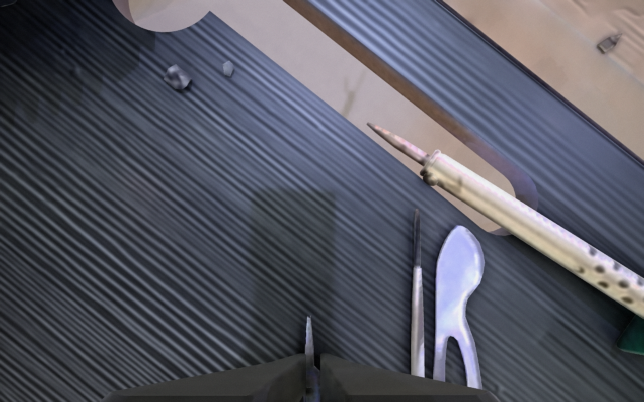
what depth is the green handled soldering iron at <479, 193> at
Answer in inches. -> 4.0 in.
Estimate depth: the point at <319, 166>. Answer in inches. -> 4.3 in.
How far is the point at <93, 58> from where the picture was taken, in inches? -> 4.3 in.
